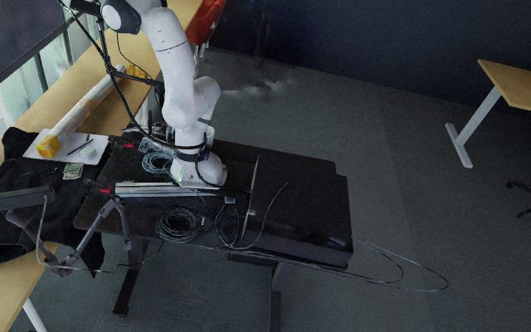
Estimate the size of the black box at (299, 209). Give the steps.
Physical span: about 40.1 cm
Edge pixels: (249, 198), (350, 222)
Span in pixels = sqrt((350 - 249)^2 + (222 - 198)^2) = 104 px
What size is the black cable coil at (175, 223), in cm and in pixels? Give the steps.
Physical span: about 14.9 cm
Edge pixels: (160, 216), (197, 234)
Span in pixels = sqrt((197 - 160)^2 + (234 - 216)^2) = 41 px
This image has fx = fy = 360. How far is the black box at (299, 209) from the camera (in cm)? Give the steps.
Depth = focal length * physical span / span in pixels = 360 * 40.1 / 104 = 138.8 cm
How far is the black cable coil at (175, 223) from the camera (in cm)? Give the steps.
Depth = focal length * physical span / span in pixels = 360 * 14.9 / 41 = 130.8 cm
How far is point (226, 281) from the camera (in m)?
2.062
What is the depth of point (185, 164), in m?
1.351
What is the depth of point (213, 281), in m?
2.047
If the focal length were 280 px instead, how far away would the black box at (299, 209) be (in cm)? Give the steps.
Depth = focal length * physical span / span in pixels = 280 * 40.1 / 104 = 108.0 cm
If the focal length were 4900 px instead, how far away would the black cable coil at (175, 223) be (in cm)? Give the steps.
Depth = focal length * physical span / span in pixels = 4900 * 14.9 / 41 = 1780.7 cm
